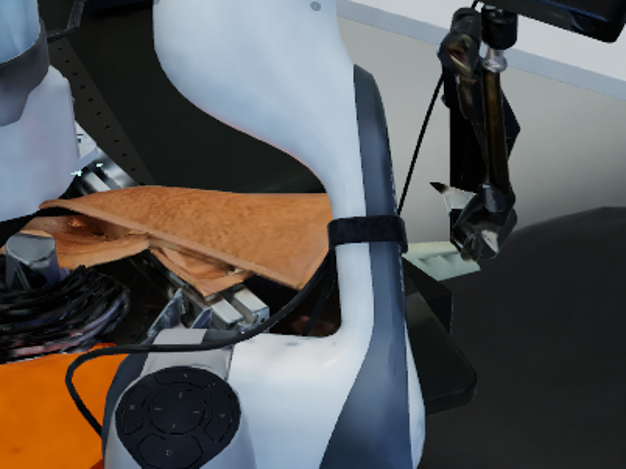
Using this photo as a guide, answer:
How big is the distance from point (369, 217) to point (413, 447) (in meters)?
0.14

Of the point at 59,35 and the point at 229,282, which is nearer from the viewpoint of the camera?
the point at 229,282

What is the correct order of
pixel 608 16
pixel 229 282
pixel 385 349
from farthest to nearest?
pixel 229 282, pixel 608 16, pixel 385 349

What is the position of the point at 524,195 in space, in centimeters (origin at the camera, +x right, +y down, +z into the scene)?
(31.5, -5.8, 314.0)

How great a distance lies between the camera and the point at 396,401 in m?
1.22

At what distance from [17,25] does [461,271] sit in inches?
17.68

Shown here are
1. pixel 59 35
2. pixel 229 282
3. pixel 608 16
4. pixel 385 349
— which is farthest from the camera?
pixel 59 35

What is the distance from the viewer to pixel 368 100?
124.0 cm

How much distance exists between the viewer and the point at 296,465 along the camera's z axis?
121.8 centimetres

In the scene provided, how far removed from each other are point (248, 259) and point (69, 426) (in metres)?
0.21

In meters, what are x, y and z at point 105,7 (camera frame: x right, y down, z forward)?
(-0.211, -0.231, 2.147)

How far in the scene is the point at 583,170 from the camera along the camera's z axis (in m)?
3.19

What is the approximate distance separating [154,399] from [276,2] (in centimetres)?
24.5

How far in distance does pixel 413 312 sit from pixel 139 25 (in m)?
0.54

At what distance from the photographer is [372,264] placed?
1.23m

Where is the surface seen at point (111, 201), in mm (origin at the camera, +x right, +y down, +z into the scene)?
(-168, -27, 1758)

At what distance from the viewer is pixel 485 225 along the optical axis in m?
1.76

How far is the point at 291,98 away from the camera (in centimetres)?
122.8

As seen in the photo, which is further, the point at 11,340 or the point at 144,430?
the point at 11,340

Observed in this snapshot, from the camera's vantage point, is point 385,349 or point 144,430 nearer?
point 144,430

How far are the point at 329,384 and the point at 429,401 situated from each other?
18.18 inches

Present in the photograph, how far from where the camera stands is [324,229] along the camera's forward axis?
172.7 cm

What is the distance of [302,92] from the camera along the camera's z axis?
122.8 centimetres
